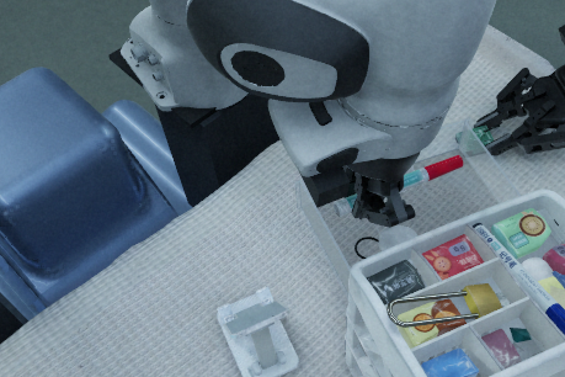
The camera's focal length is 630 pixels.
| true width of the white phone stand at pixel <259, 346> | 6.6 cm |
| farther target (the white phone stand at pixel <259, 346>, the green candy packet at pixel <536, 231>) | the white phone stand |
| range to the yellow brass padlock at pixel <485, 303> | 54.8 cm |
